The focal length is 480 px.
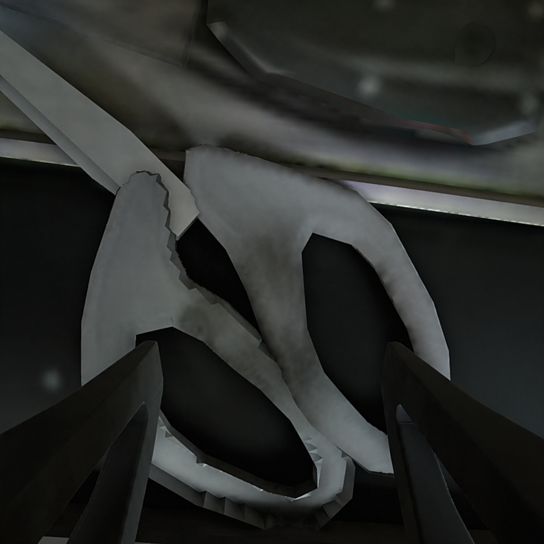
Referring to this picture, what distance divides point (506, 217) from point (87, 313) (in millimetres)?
118

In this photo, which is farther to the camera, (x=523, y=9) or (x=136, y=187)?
(x=523, y=9)

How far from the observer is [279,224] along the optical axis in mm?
129

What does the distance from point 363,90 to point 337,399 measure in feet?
0.29

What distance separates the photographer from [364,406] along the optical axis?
0.472 ft

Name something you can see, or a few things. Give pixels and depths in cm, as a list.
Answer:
- scissors [131,247]: 12.5 cm

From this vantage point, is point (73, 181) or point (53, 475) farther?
point (73, 181)

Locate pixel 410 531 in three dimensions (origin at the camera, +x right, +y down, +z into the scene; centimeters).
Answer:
(2.8, 5.2, 9.7)

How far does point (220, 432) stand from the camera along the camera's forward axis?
142mm

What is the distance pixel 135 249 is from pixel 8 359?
5.6cm

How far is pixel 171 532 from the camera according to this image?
0.12 meters

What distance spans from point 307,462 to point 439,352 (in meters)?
0.05

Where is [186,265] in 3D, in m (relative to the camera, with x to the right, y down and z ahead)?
(-0.026, -0.002, 0.146)

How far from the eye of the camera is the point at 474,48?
0.15 m

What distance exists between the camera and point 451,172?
14.7 centimetres

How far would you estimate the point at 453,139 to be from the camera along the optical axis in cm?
14.8

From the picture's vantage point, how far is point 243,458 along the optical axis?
0.465 ft

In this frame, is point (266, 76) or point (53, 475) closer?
point (53, 475)
